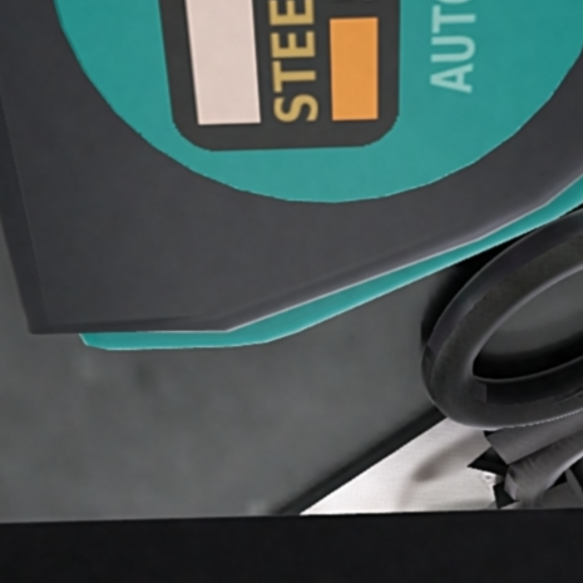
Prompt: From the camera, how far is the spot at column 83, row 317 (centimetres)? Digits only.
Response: 11

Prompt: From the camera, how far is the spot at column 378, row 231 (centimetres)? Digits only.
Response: 10

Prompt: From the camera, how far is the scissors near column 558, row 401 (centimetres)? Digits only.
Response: 17

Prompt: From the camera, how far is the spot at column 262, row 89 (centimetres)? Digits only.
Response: 9

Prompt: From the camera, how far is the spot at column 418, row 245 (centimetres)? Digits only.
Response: 10

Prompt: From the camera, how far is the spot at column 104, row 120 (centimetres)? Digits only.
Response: 10

